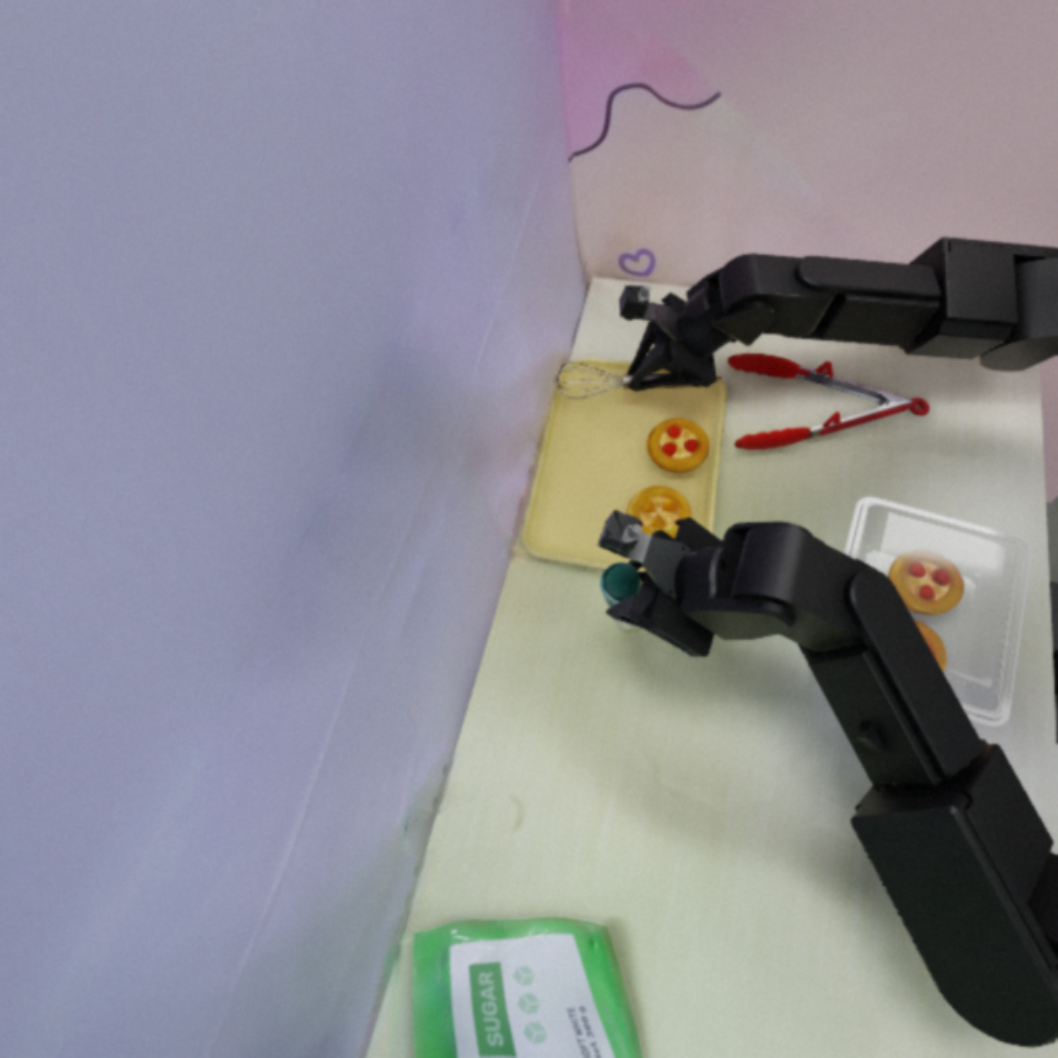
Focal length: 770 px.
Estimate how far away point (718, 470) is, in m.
0.904
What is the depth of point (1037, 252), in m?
0.799
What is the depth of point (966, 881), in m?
0.499
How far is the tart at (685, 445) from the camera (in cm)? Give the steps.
Actual size: about 7.3 cm
Edges: (646, 445), (709, 445)
Apparent size = 709 - 646 = 63 px
Depth = focal length * actual size / apparent size = 770 * 7.3 / 63 = 89.2 cm
